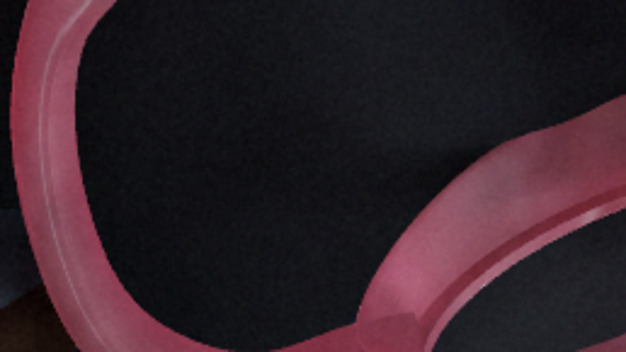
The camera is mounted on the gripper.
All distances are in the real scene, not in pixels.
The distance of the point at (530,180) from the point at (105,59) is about 5 cm.
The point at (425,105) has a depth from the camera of 16 cm.
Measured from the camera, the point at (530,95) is 16 cm away.
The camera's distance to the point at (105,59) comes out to 14 cm.
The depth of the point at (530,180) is 16 cm.
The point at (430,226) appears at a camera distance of 16 cm.
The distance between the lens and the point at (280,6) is 14 cm.
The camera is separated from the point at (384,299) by 15 cm.
